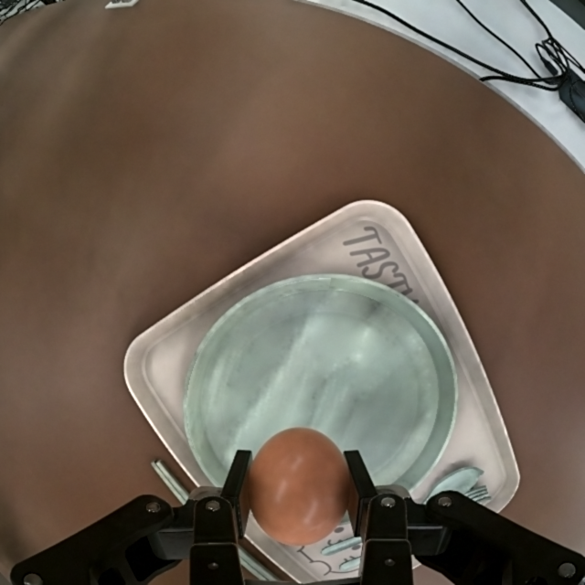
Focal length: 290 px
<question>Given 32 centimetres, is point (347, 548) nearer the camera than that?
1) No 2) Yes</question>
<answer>2) Yes</answer>
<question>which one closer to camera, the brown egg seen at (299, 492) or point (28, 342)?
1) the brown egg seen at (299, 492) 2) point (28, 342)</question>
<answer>1) the brown egg seen at (299, 492)</answer>
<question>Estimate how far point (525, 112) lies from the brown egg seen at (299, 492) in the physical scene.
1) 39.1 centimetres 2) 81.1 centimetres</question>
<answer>1) 39.1 centimetres</answer>
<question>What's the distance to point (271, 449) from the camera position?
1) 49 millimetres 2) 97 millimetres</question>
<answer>2) 97 millimetres</answer>
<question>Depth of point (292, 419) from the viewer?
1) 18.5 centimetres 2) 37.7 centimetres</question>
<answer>1) 18.5 centimetres</answer>
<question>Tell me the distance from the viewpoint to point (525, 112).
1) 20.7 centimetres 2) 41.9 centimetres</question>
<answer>1) 20.7 centimetres</answer>
